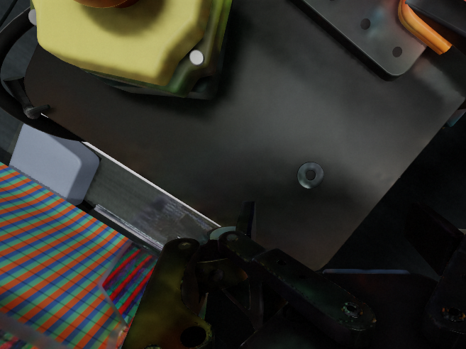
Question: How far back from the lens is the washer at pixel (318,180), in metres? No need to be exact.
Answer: Close to 0.20 m.

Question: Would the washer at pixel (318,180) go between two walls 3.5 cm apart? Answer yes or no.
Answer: yes

